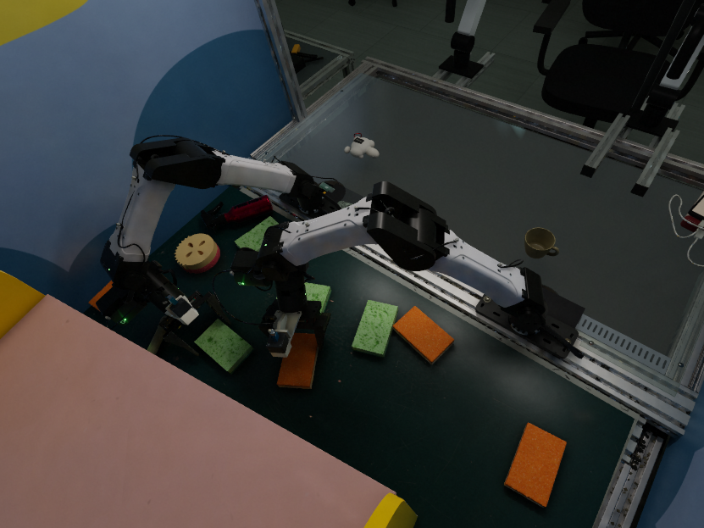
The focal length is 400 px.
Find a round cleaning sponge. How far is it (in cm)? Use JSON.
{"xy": [203, 247], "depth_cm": 99.7}
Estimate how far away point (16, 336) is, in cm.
46.9
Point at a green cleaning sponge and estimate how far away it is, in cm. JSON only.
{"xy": [224, 338], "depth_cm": 87.1}
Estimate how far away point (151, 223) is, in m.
0.75
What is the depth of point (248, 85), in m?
1.12
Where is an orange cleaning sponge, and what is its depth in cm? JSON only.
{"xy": [428, 332], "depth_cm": 83.0}
